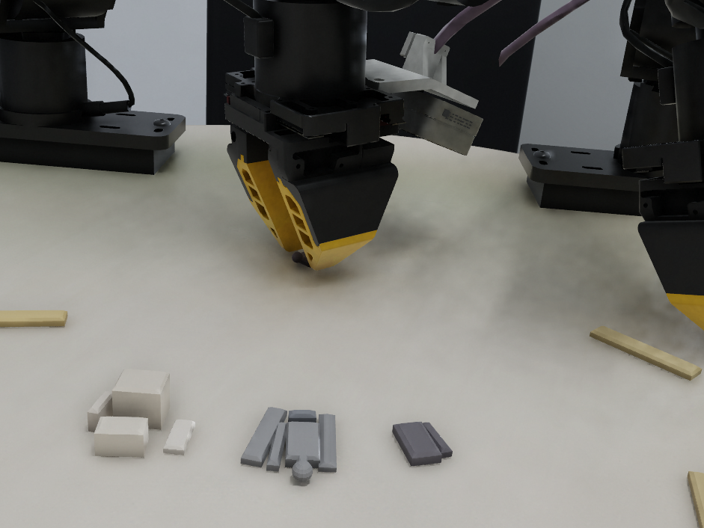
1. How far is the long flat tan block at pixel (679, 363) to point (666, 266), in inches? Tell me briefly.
Roughly 1.8 inches.
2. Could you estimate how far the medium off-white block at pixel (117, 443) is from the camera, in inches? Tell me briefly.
Looks like 11.6 inches.
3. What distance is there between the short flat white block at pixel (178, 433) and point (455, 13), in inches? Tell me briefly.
About 31.8 inches.
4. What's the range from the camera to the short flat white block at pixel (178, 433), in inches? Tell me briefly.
Roughly 12.1 inches.
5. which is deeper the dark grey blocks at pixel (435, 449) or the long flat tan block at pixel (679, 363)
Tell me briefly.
My answer is the long flat tan block.
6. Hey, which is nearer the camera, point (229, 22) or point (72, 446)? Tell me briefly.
Point (72, 446) is in front.
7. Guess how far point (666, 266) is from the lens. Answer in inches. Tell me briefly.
Maybe 15.3 inches.
